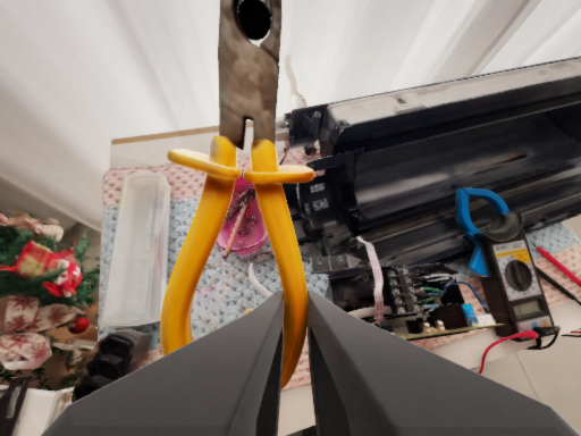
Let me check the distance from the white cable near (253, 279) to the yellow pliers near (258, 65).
Approx. 9.7 inches
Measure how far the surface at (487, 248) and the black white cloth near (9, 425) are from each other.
Approx. 27.1 inches
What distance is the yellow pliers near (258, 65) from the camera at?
Approx. 2.7 inches
